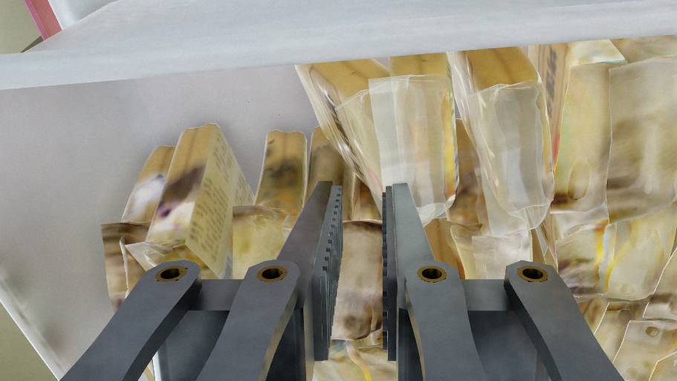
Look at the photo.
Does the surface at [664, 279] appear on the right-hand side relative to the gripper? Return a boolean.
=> true
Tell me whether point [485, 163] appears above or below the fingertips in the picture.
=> above
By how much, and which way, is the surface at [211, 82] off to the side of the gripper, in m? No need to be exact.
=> 0.07 m to the left
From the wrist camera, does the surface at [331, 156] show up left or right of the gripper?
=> left
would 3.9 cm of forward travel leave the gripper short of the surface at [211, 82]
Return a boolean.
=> true
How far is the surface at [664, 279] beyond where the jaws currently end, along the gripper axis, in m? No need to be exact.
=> 0.02 m
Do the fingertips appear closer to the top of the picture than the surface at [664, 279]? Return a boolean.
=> true
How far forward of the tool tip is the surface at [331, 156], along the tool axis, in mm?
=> 55 mm
